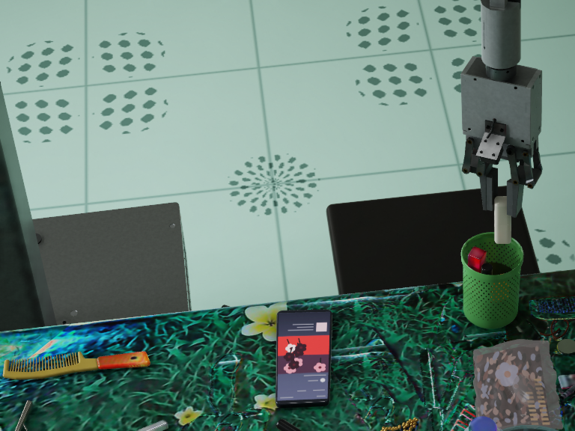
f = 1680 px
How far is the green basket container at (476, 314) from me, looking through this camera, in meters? 2.25 metres
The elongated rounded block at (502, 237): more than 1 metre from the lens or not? yes
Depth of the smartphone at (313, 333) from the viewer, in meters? 2.26 metres
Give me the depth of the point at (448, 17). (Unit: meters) 3.97 metres
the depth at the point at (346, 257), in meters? 2.77 metres
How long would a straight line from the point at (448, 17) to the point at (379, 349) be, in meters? 1.86 metres
